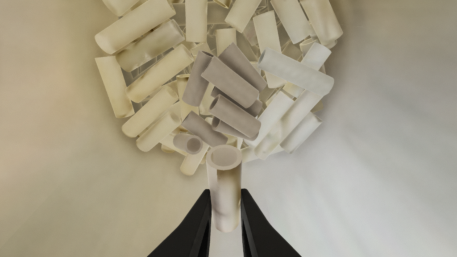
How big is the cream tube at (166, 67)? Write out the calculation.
Physical span ≈ 6.9 cm
Endpoints: (129, 98), (188, 51)
Span in the image = √((188 − 129)² + (98 − 51)²) = 75 px
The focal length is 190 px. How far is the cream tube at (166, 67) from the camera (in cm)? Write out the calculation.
Depth = focal length × physical span / span in the image = 190 × 6.9 / 75 = 17.5 cm
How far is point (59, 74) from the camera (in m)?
0.137
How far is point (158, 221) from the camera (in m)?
0.169
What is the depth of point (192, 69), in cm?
15.2
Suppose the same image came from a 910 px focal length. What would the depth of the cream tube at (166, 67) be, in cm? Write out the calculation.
Depth = focal length × physical span / span in the image = 910 × 6.9 / 75 = 83.7 cm
